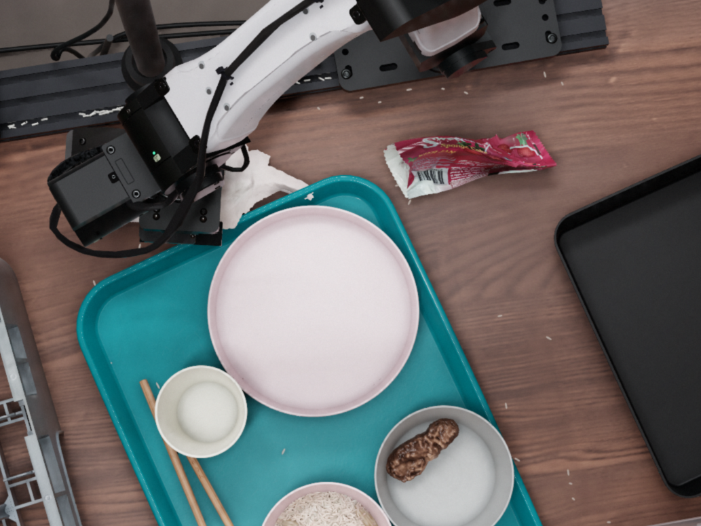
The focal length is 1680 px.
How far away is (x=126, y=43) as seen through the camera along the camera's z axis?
89.52 inches

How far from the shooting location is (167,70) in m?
1.461

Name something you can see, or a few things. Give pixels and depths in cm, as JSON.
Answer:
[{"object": "black bin tray", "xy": [648, 263], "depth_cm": 149.9}, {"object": "cream cup", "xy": [219, 410], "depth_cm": 147.6}, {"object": "red snack wrapper", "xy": [458, 165], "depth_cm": 149.5}, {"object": "grey dishwasher rack", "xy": [36, 415], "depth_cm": 140.2}, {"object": "pale pink plate", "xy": [355, 316], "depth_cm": 148.5}]

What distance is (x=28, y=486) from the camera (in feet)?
4.774

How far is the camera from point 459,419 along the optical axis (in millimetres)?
1461

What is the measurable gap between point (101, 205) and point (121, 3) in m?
0.150

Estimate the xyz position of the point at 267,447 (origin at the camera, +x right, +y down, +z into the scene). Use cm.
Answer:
(-7.3, 16.2, 147.6)

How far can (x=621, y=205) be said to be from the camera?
59.15 inches

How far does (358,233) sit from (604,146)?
23.6 centimetres

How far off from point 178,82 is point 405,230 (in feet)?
1.217

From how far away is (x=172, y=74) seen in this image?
116.8 cm

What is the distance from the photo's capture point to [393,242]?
1471mm

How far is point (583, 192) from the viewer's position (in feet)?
4.947

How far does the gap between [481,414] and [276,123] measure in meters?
0.318

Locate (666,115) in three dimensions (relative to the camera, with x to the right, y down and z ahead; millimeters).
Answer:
(286, -134, 1515)
